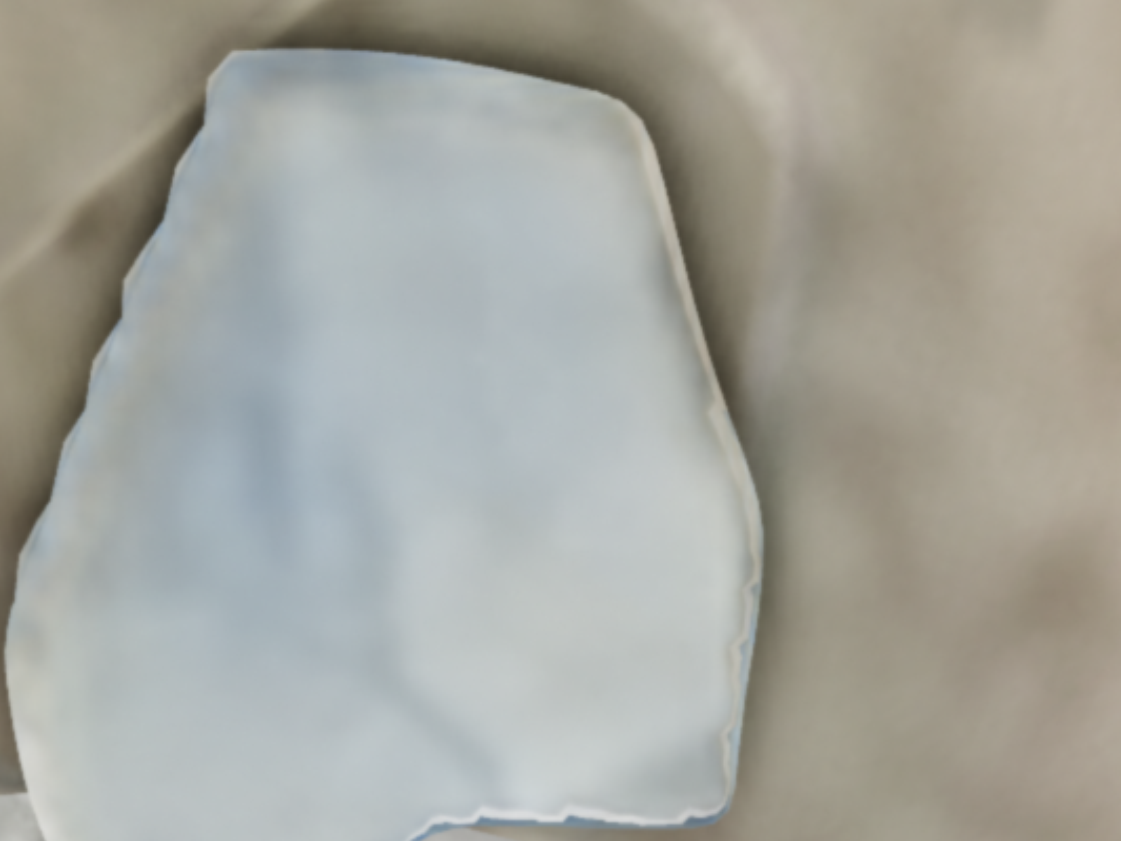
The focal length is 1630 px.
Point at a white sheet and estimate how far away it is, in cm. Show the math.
Pixel: (392, 329)
Endpoints: (225, 58), (445, 830)
Apparent span = √((445 - 225)² + (830 - 58)²) = 803 px
True span ≈ 5.7 cm
Depth = focal length · true span / apparent span = 1630 · 5.7 / 803 = 11.6 cm
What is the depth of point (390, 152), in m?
0.103
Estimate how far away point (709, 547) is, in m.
0.116
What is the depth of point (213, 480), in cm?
11.2
